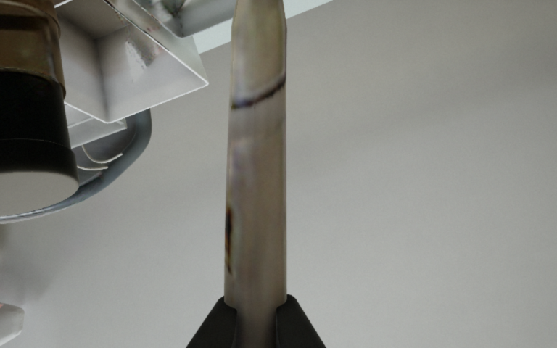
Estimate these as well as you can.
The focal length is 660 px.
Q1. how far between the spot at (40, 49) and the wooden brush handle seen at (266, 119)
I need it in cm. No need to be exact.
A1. 24 cm

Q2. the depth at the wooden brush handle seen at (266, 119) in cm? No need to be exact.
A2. 11 cm

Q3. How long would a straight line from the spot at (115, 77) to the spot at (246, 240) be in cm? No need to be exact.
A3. 48 cm

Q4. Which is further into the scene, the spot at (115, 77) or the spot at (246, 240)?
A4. The spot at (115, 77)

